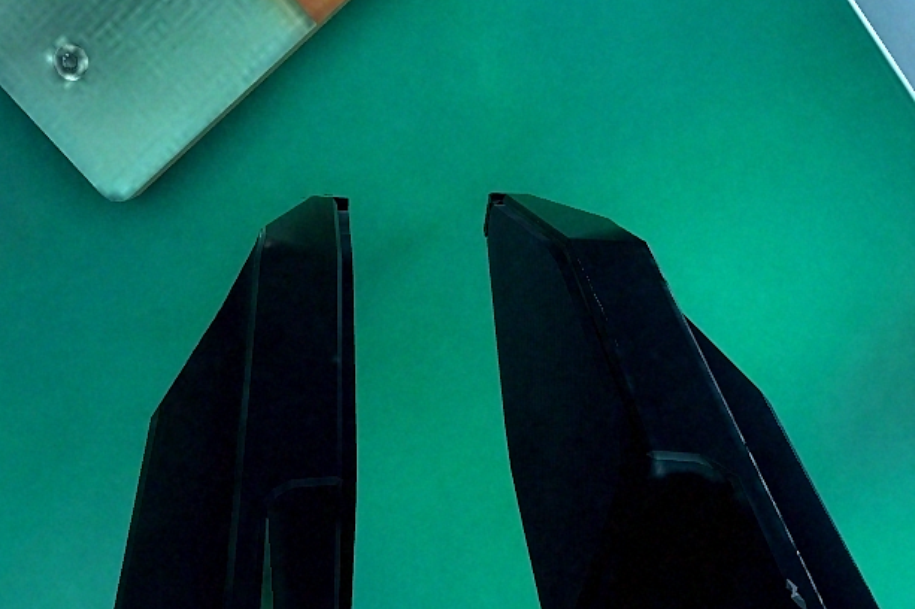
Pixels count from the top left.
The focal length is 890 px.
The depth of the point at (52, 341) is 5.9 inches.
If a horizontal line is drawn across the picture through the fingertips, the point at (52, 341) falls below it.
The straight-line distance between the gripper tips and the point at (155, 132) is 1.9 inches.
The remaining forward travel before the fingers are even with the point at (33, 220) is 1.2 inches.
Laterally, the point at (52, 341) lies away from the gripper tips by 2.3 inches to the left.
